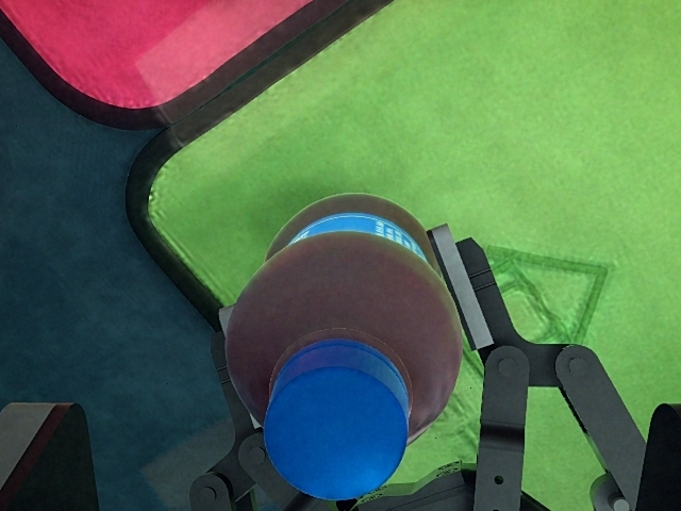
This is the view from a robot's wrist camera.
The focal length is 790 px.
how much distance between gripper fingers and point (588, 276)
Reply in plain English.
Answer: The straight-line distance between the gripper tips and point (588, 276) is 27.0 cm.
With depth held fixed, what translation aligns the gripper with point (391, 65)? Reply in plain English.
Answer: Pointing the fingers straight at point (391, 65) calls for a shift of 1.6 cm to the right and 1.2 cm up.
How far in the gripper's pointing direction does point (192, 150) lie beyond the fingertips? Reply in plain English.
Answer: The approach depth from the fingertips to point (192, 150) is about 23.7 cm.
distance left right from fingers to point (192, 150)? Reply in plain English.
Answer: Lining my fingers up with point (192, 150) takes a sideways move of 6.3 cm to the left.
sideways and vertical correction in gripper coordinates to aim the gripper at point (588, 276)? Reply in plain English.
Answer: To line the gripper up with point (588, 276) in its own frame, it should move 10.3 cm to the right and 7.7 cm down.
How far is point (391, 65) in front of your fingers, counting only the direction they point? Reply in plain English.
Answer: Along where the gripper points, the separation between its tips and point (391, 65) is 23.6 cm.
